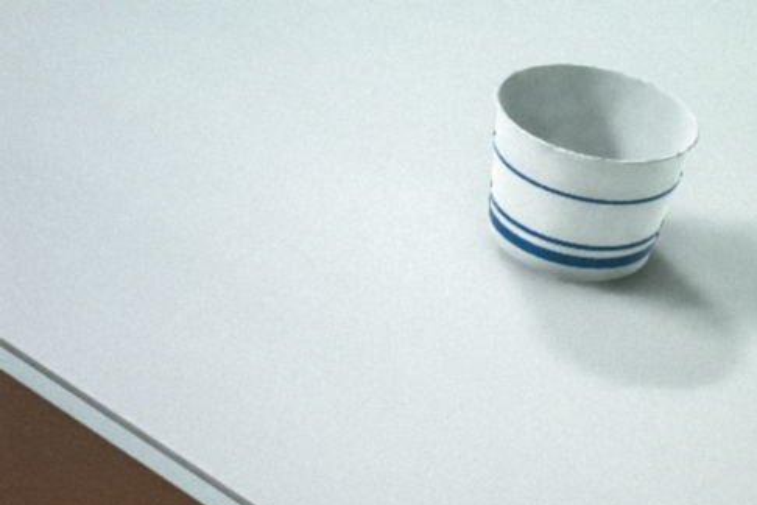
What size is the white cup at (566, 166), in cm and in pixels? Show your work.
Real size ≈ 6.6 cm
Opposite edges: (494, 142), (669, 200)
Size in pixels = √((669 - 494)² + (200 - 142)²) = 184 px
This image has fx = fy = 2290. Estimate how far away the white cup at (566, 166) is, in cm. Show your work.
Depth = focal length · real size / size in pixels = 2290 · 6.6 / 184 = 82.1 cm
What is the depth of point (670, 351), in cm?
79.5
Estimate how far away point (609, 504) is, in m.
0.713
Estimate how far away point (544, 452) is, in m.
0.730
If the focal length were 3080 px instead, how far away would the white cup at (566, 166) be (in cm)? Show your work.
Depth = focal length · real size / size in pixels = 3080 · 6.6 / 184 = 110.5 cm
